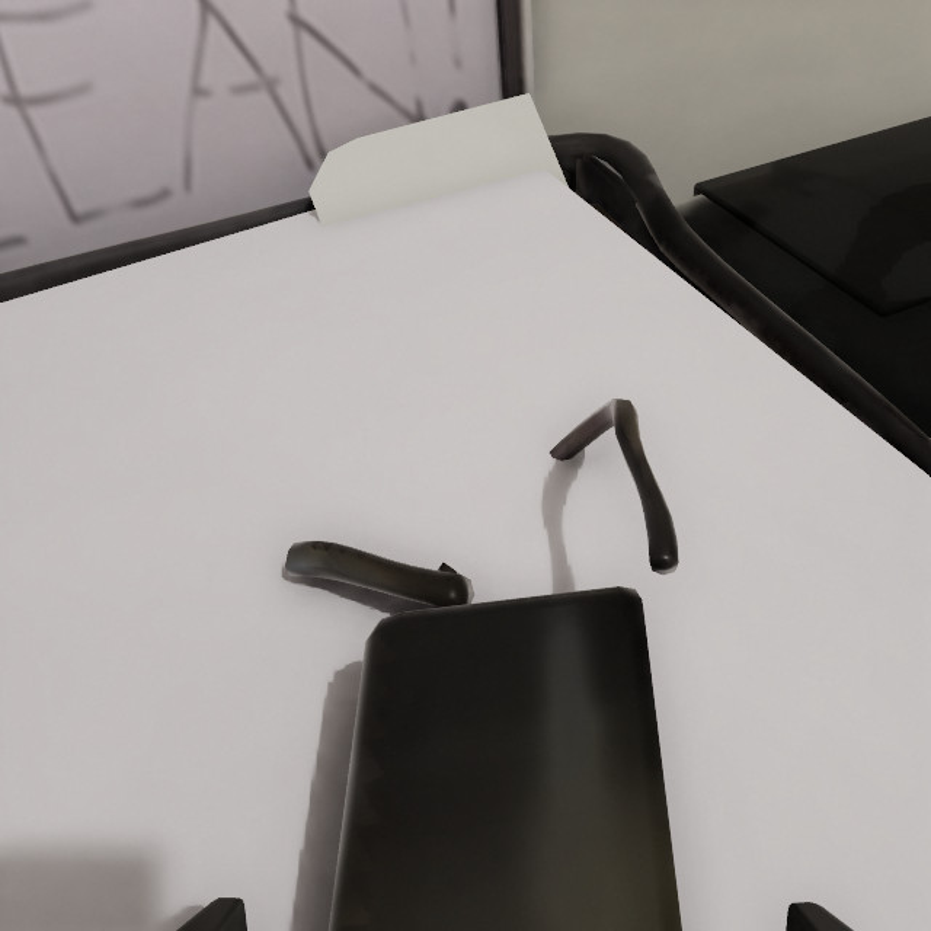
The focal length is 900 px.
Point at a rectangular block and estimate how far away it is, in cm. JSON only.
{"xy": [492, 706], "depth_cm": 12.0}
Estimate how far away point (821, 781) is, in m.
0.143
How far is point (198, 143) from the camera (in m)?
0.278
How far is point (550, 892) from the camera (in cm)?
10.4
